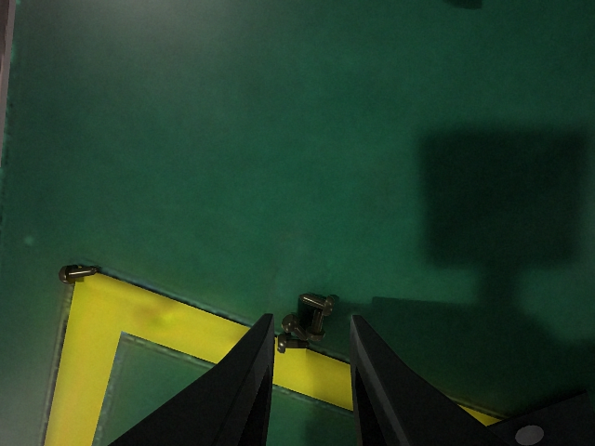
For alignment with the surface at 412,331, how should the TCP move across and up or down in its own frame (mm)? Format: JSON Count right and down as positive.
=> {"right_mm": 37, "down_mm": 17}
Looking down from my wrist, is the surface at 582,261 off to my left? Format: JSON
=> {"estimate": false}
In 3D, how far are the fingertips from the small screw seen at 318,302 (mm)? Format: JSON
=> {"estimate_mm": 16}
